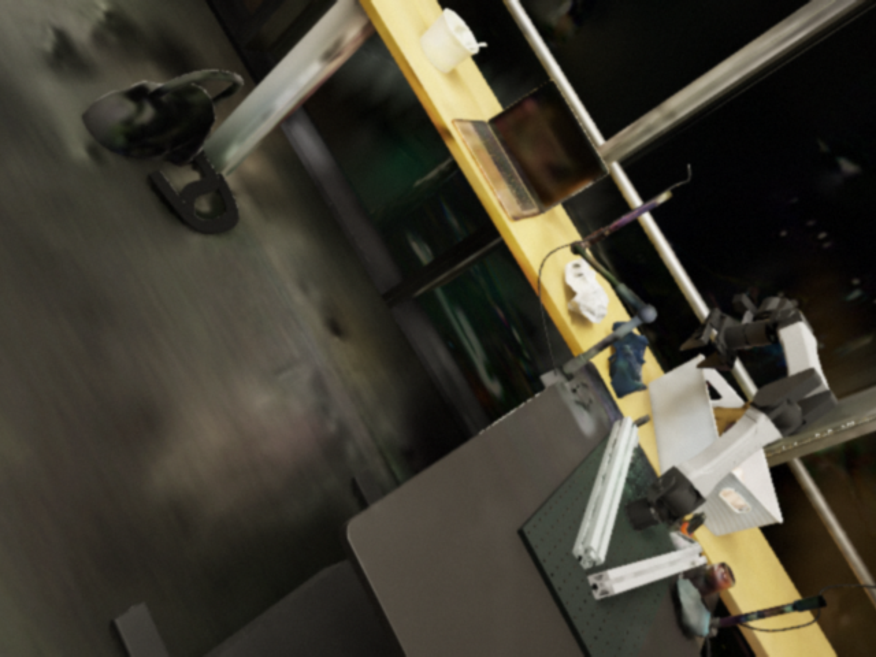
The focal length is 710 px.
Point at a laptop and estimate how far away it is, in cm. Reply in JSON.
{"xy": [526, 175], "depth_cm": 195.2}
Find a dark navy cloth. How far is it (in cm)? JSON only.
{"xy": [627, 353], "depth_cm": 178.8}
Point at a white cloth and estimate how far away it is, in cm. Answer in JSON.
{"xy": [587, 307], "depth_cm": 172.9}
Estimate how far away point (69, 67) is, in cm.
197.1
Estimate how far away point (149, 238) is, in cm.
189.9
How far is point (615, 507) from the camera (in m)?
1.339
